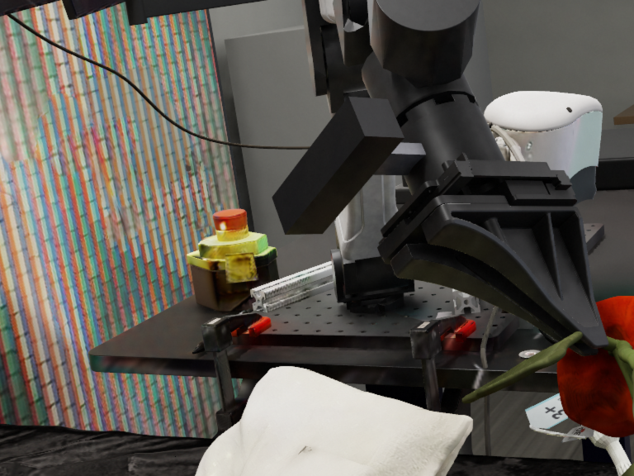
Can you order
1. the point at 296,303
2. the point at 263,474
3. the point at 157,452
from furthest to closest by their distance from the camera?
the point at 296,303 > the point at 157,452 > the point at 263,474

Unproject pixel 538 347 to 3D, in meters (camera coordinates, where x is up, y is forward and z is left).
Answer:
(-0.101, 1.004, -0.205)

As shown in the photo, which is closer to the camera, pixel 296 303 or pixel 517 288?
pixel 517 288

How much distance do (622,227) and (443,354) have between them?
0.503 m

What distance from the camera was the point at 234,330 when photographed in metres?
1.120

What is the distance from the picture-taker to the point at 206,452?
82.9 centimetres

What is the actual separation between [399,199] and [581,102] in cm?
71.1

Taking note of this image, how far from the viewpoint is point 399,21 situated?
1.856 ft

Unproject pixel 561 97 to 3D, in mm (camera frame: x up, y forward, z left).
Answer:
(133, 1024, -231)

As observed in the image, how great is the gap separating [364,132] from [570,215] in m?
0.149

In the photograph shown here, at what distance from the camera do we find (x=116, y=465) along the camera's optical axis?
1029 mm

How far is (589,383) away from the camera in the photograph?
2.025ft

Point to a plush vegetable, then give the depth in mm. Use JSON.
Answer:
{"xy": [612, 391], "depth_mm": 606}

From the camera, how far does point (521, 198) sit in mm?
592

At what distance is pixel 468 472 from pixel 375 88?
0.397 meters

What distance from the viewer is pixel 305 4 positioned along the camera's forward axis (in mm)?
899

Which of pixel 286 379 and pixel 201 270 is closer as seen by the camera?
pixel 286 379

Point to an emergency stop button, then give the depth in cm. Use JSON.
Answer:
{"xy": [224, 254], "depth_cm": 123.4}

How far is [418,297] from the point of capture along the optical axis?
117.1 cm
